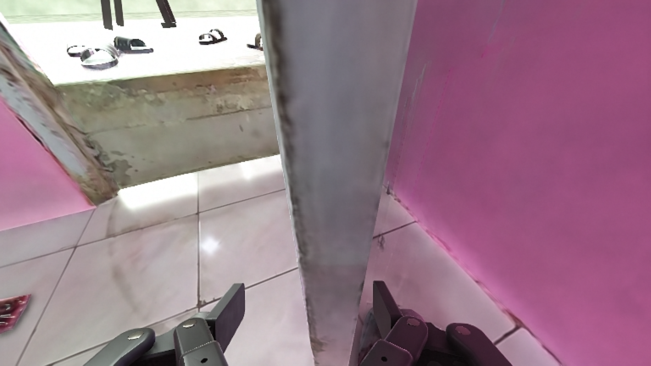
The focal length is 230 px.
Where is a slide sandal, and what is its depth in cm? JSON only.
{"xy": [102, 58], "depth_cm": 82.0}
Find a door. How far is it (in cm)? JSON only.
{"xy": [322, 46], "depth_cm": 5.7}
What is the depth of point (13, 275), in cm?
54.5
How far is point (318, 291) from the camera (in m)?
0.139
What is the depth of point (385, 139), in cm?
7.3
